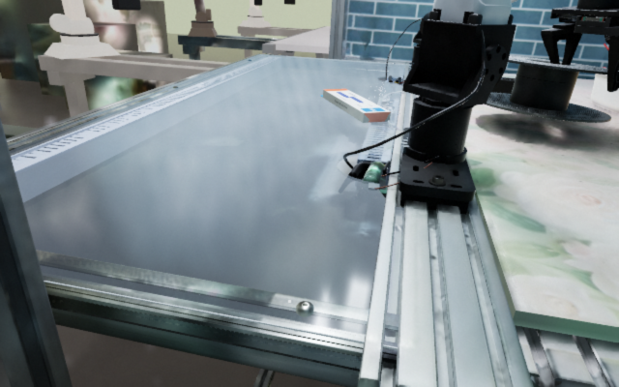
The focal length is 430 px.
1. what depth is the spot at pixel (491, 113) at
[metres] Return JSON.
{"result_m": 0.76}
2. In this photo, does the dark grey spool located at (538, 94) lie less than 0.31 metres from the point the shot was taken from? Return JSON.
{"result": false}
3. So how far is the dark grey spool located at (538, 94) from the white rectangular box located at (351, 104) in metres? Return JSON.
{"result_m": 0.28}
4. How far back from the lens is the white rectangular box located at (351, 104) in metres? Return JSON.
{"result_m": 0.71}
5. Judging from the image, how far is the spot at pixel (510, 162) from the spot at pixel (491, 113) in metres? Return JSON.
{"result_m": 0.26}
